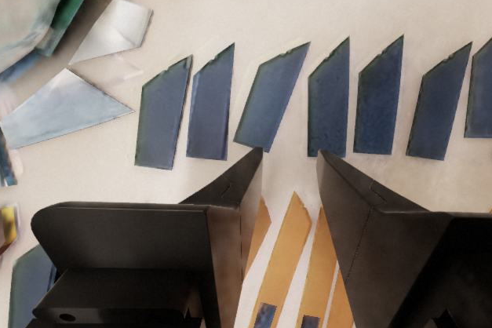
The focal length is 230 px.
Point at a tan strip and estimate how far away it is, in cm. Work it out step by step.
Position in the image: (271, 288)
Opposite edges: (267, 265), (293, 274)
Span in the image = √((293 − 267)² + (274 − 265)²) = 28 px
Actual span ≈ 1.7 cm
Depth = focal length × actual span ÷ span in the image = 230 × 1.7 ÷ 28 = 14.0 cm
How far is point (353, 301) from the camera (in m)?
0.07
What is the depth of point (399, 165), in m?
0.14
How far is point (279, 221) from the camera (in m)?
0.14
